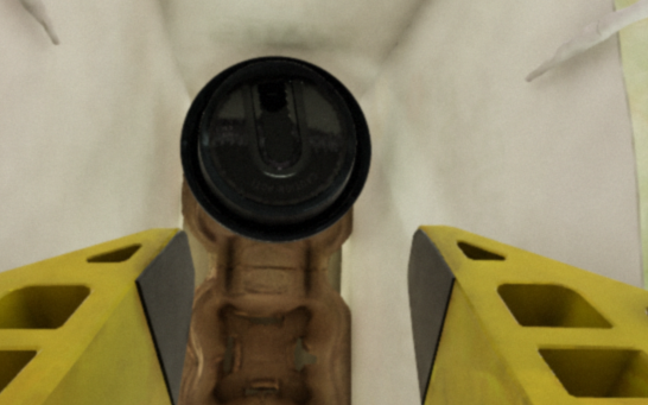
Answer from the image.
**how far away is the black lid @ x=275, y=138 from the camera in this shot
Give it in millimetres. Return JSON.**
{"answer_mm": 232}

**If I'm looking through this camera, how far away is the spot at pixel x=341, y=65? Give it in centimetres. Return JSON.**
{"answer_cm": 27.6}

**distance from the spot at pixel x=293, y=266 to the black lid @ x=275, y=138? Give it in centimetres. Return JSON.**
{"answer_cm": 10.1}

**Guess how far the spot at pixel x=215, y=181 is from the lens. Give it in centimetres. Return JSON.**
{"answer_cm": 22.4}

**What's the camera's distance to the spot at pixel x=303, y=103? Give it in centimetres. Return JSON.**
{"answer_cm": 23.6}

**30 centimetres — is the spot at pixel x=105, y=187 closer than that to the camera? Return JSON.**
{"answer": true}

